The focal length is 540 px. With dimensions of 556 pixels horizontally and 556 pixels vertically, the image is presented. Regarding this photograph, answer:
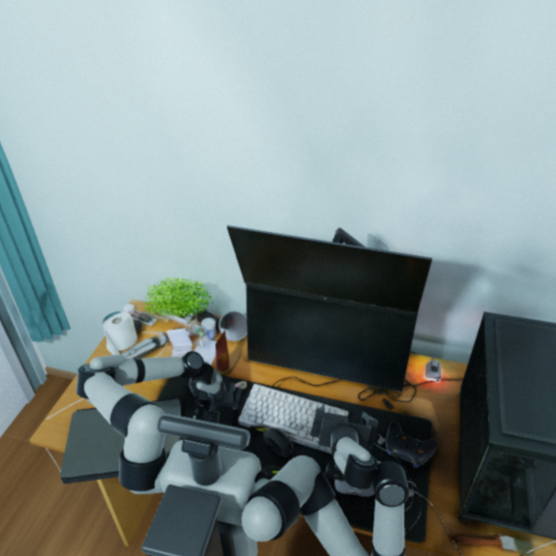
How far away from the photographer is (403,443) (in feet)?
5.28

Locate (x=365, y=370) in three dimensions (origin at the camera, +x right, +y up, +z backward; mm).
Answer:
(283, -302, -1774)

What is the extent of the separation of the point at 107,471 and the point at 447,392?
3.566 feet

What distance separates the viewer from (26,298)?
235.1 cm

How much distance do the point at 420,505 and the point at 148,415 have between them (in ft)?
2.76

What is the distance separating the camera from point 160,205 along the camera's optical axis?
192.8cm

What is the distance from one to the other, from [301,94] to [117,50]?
1.850ft

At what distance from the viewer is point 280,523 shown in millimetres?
1055

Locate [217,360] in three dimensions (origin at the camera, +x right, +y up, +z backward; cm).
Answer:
(-20.3, -27.3, -181.8)

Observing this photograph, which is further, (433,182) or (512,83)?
(433,182)

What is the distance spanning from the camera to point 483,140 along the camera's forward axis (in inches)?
57.65

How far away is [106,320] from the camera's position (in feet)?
6.38

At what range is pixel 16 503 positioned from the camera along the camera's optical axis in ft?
7.58

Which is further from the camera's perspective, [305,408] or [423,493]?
[305,408]

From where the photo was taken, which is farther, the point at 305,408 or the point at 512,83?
the point at 305,408

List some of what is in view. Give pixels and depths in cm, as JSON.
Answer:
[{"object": "computer case", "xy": [510, 483], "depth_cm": 131.6}, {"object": "black monitor", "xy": [323, 335], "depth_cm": 173.7}, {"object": "paper roll", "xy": [122, 324], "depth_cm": 192.6}, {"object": "green plant", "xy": [178, 304], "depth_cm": 190.9}]

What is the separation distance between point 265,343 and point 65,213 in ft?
3.08

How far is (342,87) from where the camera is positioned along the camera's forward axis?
1.48 metres
